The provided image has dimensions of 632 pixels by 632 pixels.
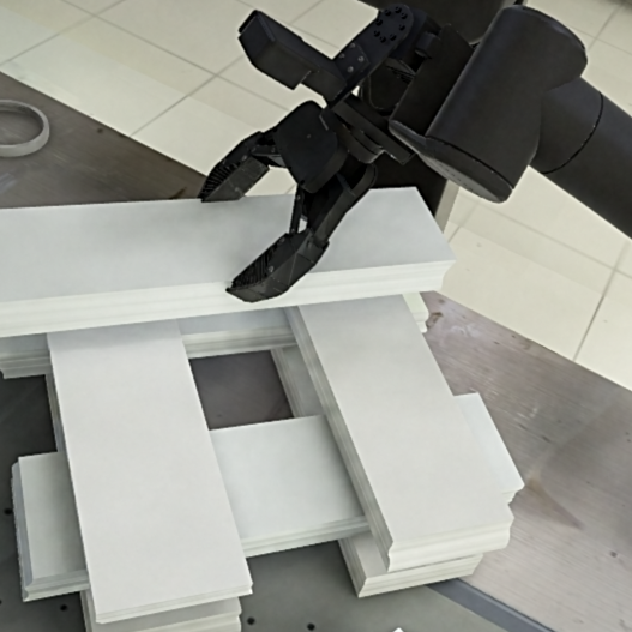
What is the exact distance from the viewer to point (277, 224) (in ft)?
2.755

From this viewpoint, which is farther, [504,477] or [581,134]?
[504,477]

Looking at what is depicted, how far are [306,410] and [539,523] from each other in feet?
0.756

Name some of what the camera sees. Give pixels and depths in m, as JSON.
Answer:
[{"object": "grey tape roll", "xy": [31, 144], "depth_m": 1.075}]

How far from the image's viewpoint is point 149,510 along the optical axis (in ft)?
2.275

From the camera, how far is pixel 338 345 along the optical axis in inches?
32.88

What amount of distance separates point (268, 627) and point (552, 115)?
1.415ft

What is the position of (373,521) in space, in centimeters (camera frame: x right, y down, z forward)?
(4.4, 15.5, 74.3)

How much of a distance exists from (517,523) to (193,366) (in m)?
0.326

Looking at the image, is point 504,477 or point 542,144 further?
point 504,477

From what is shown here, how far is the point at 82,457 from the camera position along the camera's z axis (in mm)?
714

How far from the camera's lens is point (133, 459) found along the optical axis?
0.720m

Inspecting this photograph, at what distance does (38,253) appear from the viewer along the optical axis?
76.3 centimetres

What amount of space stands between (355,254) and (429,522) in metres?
0.237

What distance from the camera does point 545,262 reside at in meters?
2.409

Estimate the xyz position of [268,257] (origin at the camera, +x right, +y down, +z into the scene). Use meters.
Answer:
(-0.036, -0.046, 0.765)

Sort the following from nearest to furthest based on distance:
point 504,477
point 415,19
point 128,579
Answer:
point 128,579
point 415,19
point 504,477

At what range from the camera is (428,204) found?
1295mm
